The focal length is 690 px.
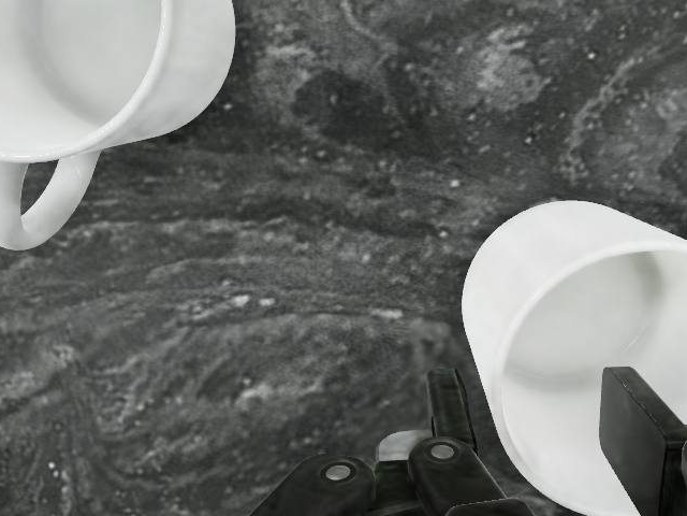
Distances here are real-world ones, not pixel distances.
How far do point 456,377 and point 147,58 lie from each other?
16.2cm

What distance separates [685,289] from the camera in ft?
0.74

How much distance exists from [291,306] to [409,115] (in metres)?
0.09

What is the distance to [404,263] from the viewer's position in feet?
0.86

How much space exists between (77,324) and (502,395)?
0.17 meters

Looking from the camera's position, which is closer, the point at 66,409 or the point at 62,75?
the point at 62,75

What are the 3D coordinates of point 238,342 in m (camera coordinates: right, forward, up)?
(-0.041, 0.274, -0.033)

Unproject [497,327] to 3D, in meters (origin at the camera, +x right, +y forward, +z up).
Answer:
(0.042, 0.184, -0.019)

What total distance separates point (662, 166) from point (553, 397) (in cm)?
9.5

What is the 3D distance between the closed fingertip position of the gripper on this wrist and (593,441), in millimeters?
72

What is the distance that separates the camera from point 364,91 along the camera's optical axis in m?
0.25

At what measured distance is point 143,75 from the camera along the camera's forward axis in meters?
0.25

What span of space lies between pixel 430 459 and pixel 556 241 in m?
0.10

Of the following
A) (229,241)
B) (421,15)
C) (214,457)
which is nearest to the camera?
(421,15)

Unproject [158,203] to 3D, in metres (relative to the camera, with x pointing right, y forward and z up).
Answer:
(-0.070, 0.263, 0.021)

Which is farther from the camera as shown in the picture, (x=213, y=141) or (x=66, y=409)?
(x=66, y=409)

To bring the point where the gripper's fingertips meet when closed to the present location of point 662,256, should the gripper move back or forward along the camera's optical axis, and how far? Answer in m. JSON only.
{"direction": "forward", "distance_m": 0.066}

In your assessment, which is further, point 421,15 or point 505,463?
point 505,463

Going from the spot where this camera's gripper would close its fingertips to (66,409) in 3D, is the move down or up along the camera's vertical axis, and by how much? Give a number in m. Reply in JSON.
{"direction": "down", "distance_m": 0.026}

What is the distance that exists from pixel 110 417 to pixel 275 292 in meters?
0.09

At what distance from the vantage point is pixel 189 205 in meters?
0.26

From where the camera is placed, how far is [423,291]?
266mm

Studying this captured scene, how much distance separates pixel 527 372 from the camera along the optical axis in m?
0.26

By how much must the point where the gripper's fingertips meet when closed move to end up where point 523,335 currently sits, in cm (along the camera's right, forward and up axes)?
(2.4, 9.4, 0.5)

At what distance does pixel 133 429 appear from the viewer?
0.28 metres

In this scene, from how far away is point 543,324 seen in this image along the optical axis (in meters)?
0.26

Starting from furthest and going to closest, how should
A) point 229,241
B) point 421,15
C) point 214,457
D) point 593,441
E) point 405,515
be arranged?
point 214,457
point 229,241
point 421,15
point 593,441
point 405,515
